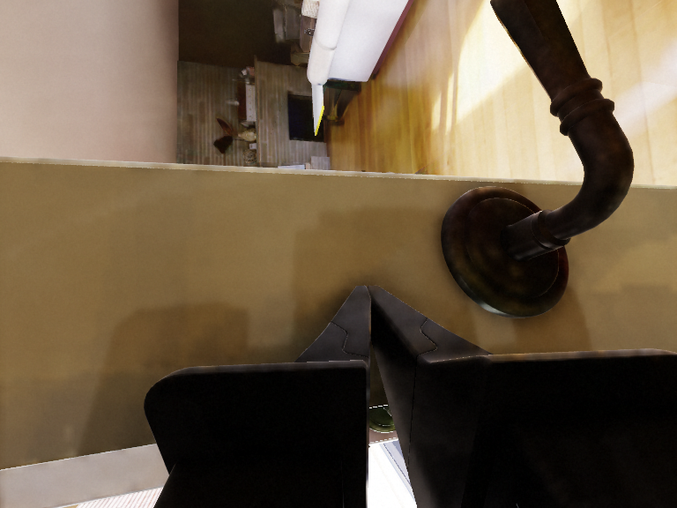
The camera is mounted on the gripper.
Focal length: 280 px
Seen from the camera, point [675, 293] lies at a depth of 15.7cm.
The camera's distance to point [290, 398] comes out to 3.5cm.
Of point [211, 385] and point [92, 204], the one with the larger depth is point [92, 204].
